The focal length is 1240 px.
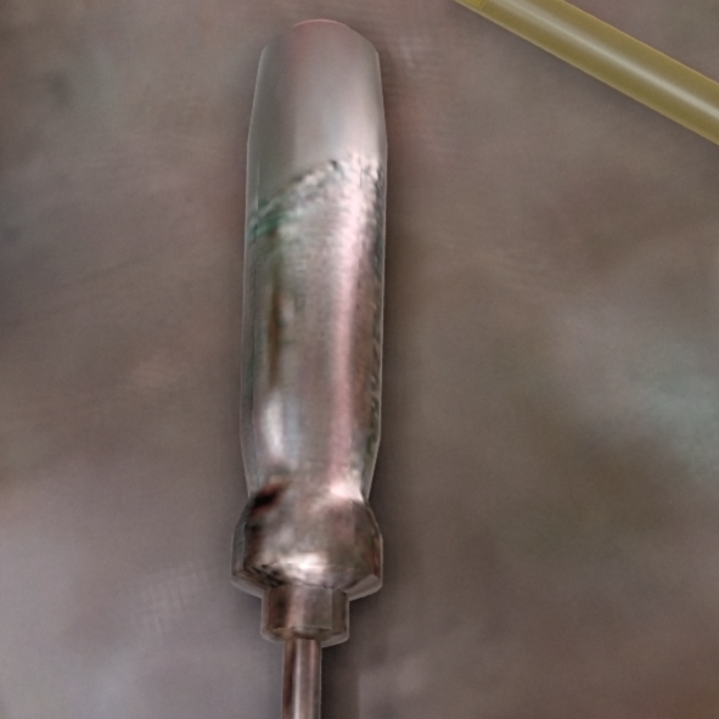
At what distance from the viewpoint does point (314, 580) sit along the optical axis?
0.624ft

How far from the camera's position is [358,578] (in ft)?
0.630

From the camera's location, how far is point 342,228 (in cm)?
21.3

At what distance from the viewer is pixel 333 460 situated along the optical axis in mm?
197

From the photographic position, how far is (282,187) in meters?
0.216

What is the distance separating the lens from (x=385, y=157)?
22.8cm

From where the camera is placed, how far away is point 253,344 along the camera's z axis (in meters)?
0.208

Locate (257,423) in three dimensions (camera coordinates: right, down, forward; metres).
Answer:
(-0.017, 0.011, 0.201)

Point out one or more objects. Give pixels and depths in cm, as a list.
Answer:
- screwdriver (297, 131): 22.0 cm

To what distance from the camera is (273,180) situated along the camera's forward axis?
21.8cm

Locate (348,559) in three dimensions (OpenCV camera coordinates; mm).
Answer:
(-2, 31, 189)
